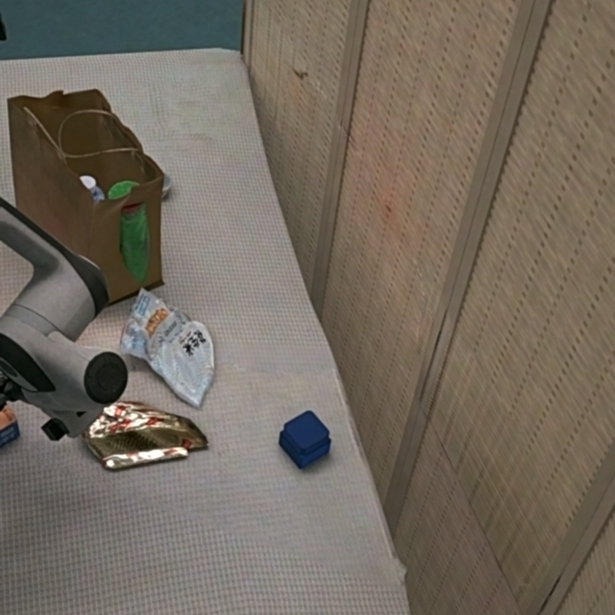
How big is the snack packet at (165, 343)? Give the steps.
Physical span ≈ 17.8 cm
Edge pixels: (128, 318), (213, 375)
Apparent span = √((213 − 128)² + (375 − 318)²) = 102 px
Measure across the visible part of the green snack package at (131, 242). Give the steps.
Physical span ≈ 5.5 cm
Edge pixels: (119, 242), (149, 242)
Apparent span = 149 − 119 = 30 px
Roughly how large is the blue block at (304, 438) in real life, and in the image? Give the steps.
Physical span ≈ 8.4 cm
Edge pixels: (284, 451), (325, 426)
Apparent span = √((325 − 284)² + (451 − 426)²) = 48 px
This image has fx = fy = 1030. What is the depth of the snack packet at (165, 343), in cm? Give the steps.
Distance from the camera = focal length × physical span ÷ apparent span = 1030 × 17.8 ÷ 102 = 179.7 cm
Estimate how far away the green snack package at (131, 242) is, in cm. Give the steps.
Distance from the camera = focal length × physical span ÷ apparent span = 1030 × 5.5 ÷ 30 = 188.8 cm
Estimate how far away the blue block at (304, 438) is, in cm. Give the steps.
Distance from the camera = focal length × physical span ÷ apparent span = 1030 × 8.4 ÷ 48 = 180.2 cm
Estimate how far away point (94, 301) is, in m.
1.376
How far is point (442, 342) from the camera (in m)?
1.766
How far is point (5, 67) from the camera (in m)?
2.253
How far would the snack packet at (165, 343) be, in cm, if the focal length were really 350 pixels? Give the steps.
Distance from the camera = focal length × physical span ÷ apparent span = 350 × 17.8 ÷ 102 = 61.1 cm
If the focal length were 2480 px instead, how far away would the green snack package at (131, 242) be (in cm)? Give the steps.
Distance from the camera = focal length × physical span ÷ apparent span = 2480 × 5.5 ÷ 30 = 454.7 cm
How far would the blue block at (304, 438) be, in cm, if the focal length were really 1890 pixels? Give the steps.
Distance from the camera = focal length × physical span ÷ apparent span = 1890 × 8.4 ÷ 48 = 330.8 cm
